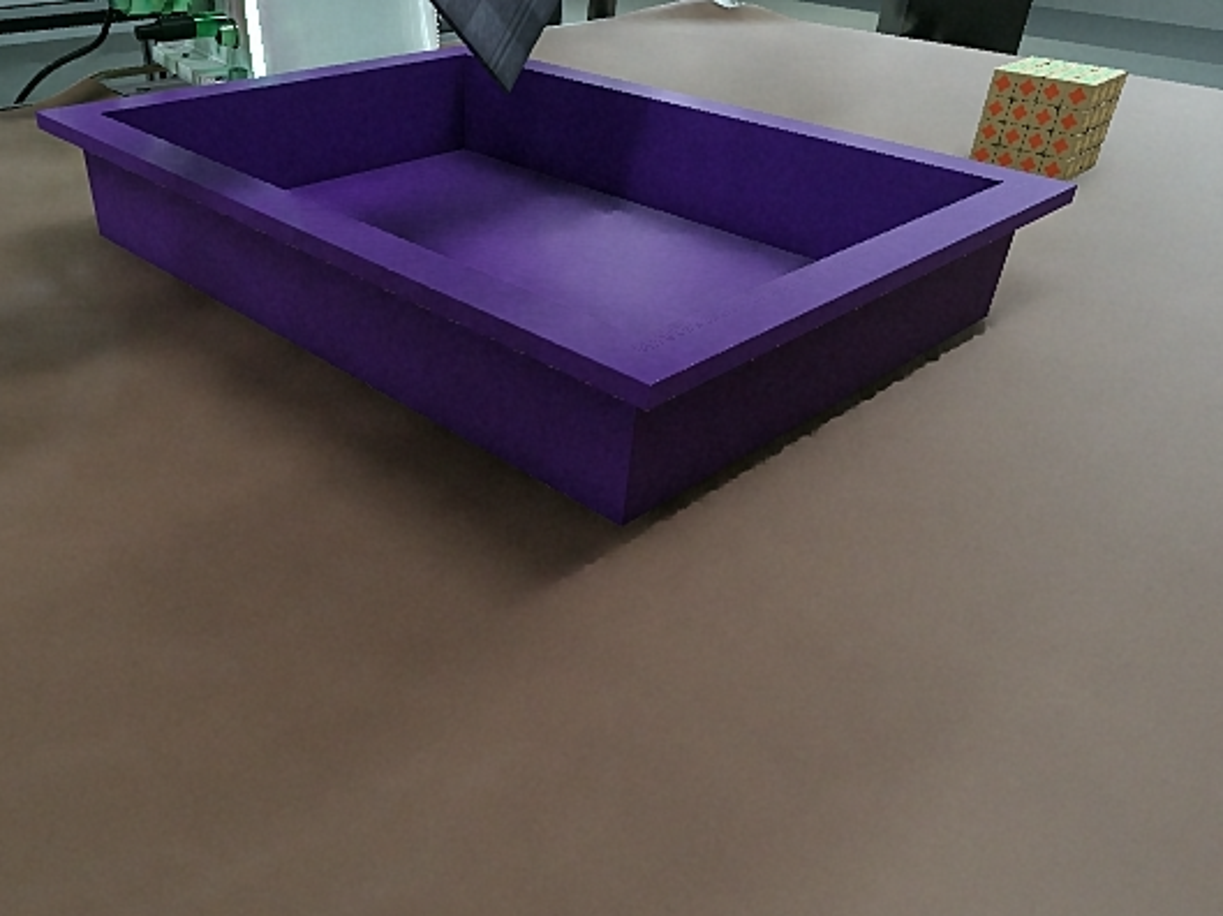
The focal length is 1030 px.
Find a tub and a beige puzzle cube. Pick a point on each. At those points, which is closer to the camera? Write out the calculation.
Tub: pixel (465, 230), depth: about 54.1 cm
Beige puzzle cube: pixel (1018, 126), depth: about 64.7 cm
Comparison: 54.1 < 64.7
Closer: tub
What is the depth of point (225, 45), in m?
0.665
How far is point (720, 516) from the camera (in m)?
0.335
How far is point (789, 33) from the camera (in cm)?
105.9
